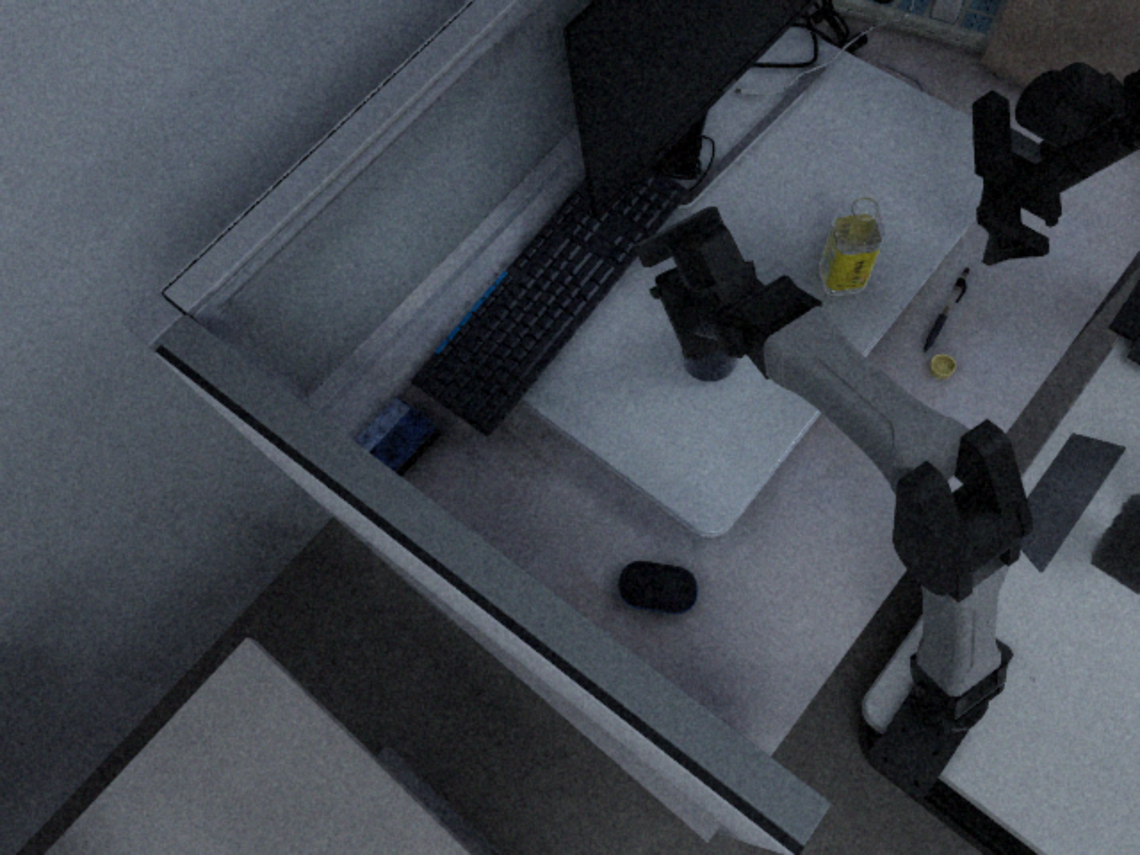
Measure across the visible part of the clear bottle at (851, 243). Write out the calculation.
Real size: about 6.3 cm
Edge pixels: (828, 237), (879, 252)
Size in the image = sqrt((879 - 828)^2 + (252 - 237)^2) = 53 px
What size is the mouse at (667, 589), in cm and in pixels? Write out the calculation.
Real size: about 9.5 cm
Edge pixels: (618, 581), (697, 594)
Size in the image = sqrt((697 - 618)^2 + (594 - 581)^2) = 80 px
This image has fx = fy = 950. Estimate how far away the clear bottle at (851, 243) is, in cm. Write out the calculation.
Depth = focal length * real size / size in the image = 950 * 6.3 / 53 = 112.9 cm
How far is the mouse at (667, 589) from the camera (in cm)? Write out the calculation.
Depth = focal length * real size / size in the image = 950 * 9.5 / 80 = 112.8 cm
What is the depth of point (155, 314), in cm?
85.7
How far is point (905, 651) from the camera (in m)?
1.09
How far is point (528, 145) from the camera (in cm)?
117.2
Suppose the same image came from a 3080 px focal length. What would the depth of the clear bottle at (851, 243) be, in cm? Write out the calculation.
Depth = focal length * real size / size in the image = 3080 * 6.3 / 53 = 366.1 cm
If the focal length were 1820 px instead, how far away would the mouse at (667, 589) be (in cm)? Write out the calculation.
Depth = focal length * real size / size in the image = 1820 * 9.5 / 80 = 216.1 cm
